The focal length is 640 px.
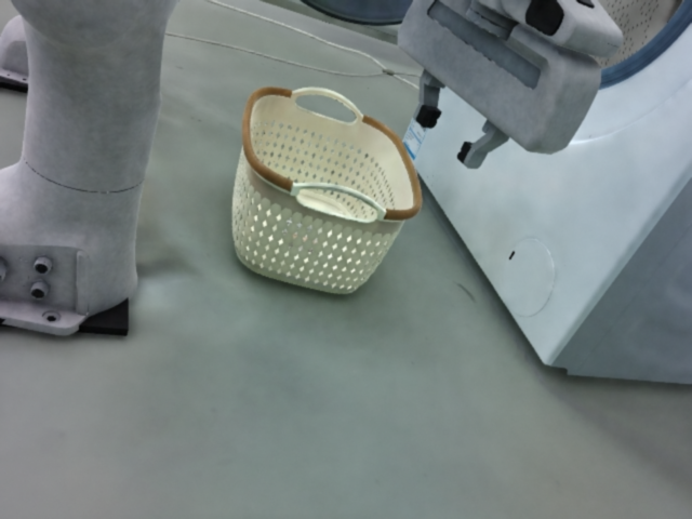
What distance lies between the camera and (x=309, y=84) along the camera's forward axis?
4.789 ft

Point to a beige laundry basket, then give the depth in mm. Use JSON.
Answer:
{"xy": [305, 245], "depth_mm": 765}

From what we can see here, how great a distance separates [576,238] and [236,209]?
1.411 feet

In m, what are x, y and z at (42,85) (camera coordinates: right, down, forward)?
(-0.244, -0.140, 0.516)

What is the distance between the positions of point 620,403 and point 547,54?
0.59m

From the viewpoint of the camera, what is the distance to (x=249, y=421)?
0.62m

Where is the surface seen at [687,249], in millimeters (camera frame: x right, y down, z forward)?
(404, -12, 758)

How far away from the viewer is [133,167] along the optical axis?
0.58 metres

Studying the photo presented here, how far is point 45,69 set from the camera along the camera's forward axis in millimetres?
498

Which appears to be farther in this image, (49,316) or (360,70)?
(360,70)

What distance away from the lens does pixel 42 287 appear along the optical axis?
598mm

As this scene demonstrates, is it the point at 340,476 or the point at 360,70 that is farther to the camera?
the point at 360,70

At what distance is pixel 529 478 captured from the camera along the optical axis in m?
0.70

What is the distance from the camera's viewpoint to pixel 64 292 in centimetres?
61.4

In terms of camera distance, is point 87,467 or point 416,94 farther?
point 416,94

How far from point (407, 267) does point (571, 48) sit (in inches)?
21.49

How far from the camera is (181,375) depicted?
635mm

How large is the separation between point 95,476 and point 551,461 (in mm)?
493
